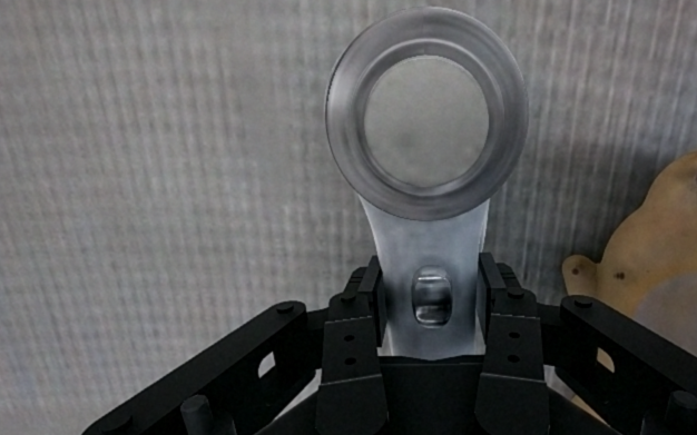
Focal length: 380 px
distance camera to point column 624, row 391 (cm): 7.7
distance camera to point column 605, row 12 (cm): 16.5
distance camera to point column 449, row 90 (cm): 8.6
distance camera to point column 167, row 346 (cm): 26.5
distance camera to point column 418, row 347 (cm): 13.0
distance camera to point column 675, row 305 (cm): 12.9
